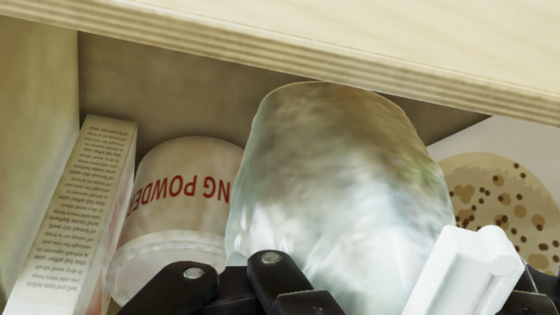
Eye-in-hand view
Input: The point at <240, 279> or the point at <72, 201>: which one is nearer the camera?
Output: the point at <240, 279>
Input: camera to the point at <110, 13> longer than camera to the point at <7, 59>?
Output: no
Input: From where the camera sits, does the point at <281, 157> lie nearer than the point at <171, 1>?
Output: no
